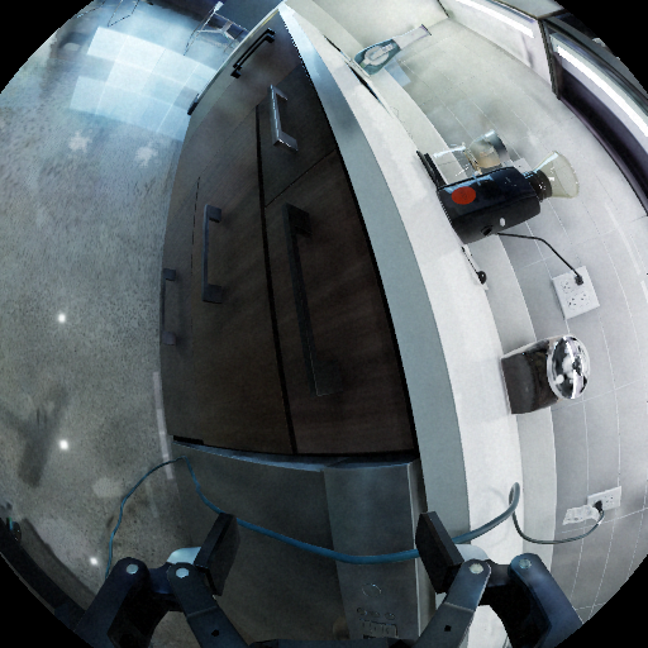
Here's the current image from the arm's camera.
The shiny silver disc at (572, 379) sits 0.36 metres from the camera.
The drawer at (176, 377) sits 0.63 metres from the camera.
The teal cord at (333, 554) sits 0.18 metres from the camera.
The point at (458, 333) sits 0.26 metres from the camera.
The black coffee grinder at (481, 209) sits 0.49 metres from the camera.
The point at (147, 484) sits 0.62 metres from the camera.
